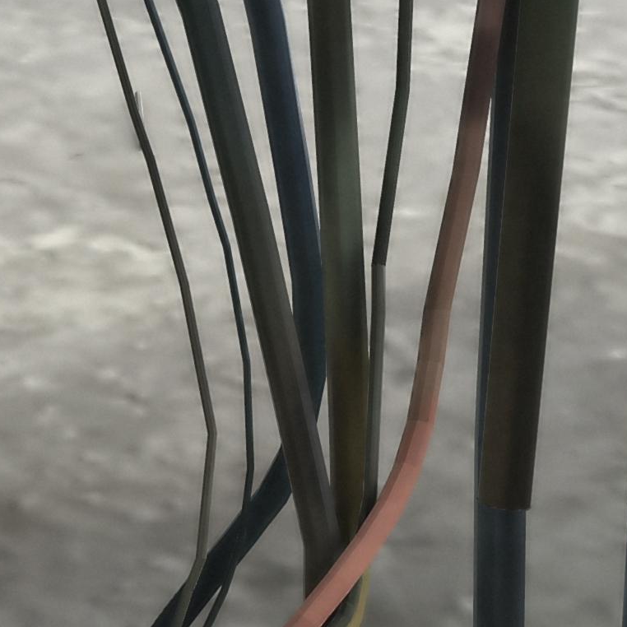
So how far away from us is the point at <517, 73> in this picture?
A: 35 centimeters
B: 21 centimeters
A
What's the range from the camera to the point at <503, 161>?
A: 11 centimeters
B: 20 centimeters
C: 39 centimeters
C
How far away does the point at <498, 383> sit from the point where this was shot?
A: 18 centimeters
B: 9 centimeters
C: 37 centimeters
C
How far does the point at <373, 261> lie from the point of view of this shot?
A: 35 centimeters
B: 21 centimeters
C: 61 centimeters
A
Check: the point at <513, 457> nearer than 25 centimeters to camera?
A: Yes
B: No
B
